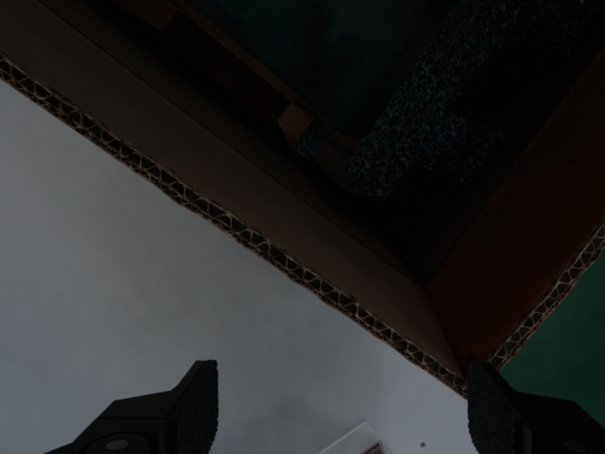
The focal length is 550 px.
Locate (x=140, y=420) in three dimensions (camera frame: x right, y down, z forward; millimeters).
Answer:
(-32, 38, 113)

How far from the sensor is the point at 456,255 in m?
0.301

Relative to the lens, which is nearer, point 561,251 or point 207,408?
point 207,408

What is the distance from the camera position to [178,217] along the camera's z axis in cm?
37.7

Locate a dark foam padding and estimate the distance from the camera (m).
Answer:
(435, 69), 0.321 m

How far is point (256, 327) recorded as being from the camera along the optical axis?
1.316ft

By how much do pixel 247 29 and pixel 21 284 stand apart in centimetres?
22.5

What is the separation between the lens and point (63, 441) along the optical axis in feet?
1.348

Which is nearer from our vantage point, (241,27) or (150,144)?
(150,144)

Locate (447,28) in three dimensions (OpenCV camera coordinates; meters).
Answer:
(0.084, -0.115, 0.316)

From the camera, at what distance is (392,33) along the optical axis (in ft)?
1.239

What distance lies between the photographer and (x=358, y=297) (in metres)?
0.189

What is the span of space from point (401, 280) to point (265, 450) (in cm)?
21.4

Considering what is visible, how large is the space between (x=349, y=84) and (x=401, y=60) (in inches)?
1.64

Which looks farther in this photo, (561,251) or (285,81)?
(285,81)

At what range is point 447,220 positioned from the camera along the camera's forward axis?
34.2 cm

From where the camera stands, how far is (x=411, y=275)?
0.339m

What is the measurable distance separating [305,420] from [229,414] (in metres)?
0.057
